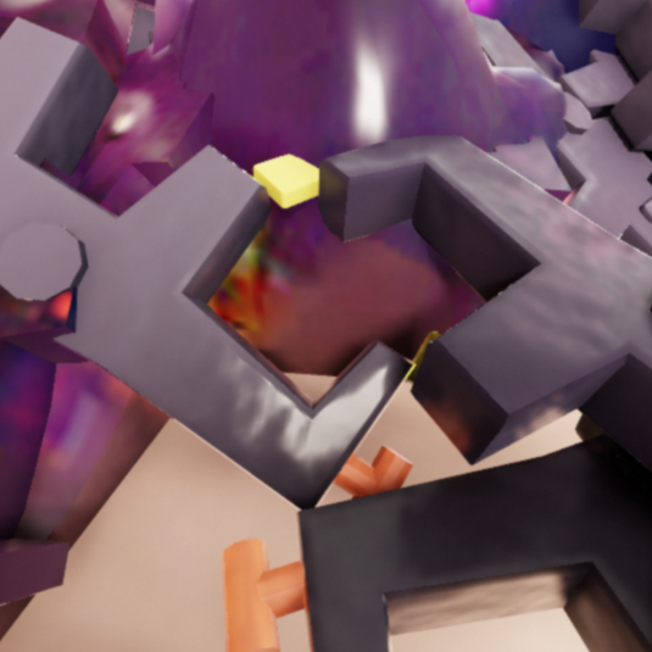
Query: Is pixel <234, 648> farther from the camera than pixel <240, 39>? Answer yes or no.
Result: no
Query: Is pixel <4, 501> farther from the camera than pixel <350, 352>? Answer yes or no.
Result: no
Query: What's the distance to pixel <295, 287> from the camera position?
Result: 72 mm
Query: depth from camera for pixel <572, 161>
Result: 71 mm
Query: Roughly how far is pixel <295, 287> from pixel <4, 501> in the actual scene?
Result: 45 mm
Query: From the camera, how far is pixel <534, 72>?
Result: 72 mm
Query: Distance of pixel <240, 39> relative to pixel <572, 161>?
Result: 59 mm
